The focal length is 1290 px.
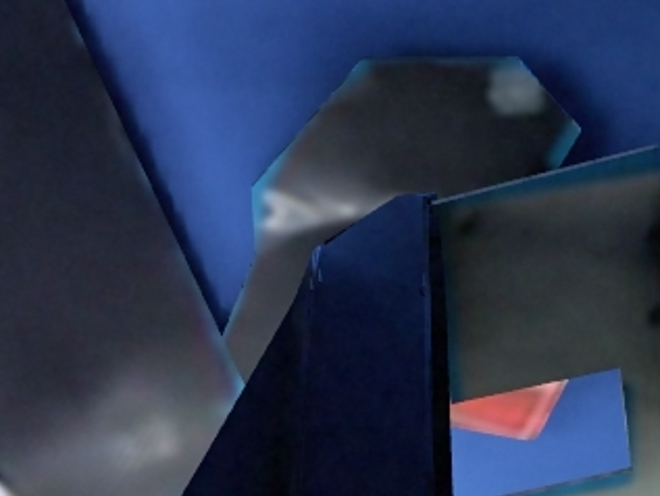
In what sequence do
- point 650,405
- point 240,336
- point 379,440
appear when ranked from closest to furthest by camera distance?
point 379,440, point 650,405, point 240,336

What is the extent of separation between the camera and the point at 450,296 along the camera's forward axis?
4.21 inches

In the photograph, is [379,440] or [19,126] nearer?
[379,440]

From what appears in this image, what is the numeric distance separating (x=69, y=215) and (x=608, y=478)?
5.8cm

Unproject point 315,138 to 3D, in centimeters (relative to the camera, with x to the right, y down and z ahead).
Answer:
(-0.1, -1.1, 12.7)

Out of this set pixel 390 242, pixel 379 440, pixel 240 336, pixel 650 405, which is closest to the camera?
pixel 379 440

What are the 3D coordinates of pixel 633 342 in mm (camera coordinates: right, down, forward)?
(26, 8, 111)

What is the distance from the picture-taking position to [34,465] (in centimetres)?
14.4

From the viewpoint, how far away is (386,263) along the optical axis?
8.5 centimetres

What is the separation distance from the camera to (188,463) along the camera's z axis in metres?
0.150

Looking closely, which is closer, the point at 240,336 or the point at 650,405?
the point at 650,405

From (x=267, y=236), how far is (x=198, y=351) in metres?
0.017

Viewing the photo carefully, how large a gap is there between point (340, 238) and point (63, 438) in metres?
0.063

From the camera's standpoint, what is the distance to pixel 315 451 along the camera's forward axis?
0.068 meters

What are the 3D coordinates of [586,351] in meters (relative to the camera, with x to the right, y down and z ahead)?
(0.022, 0.009, 0.111)

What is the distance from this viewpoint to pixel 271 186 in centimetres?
13.1

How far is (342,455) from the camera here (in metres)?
0.068

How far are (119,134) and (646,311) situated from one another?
0.054m

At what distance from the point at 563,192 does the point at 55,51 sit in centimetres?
5.1

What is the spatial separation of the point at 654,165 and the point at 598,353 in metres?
0.018

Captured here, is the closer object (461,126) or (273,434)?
(273,434)

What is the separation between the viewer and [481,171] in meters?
0.126

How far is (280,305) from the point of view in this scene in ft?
0.461
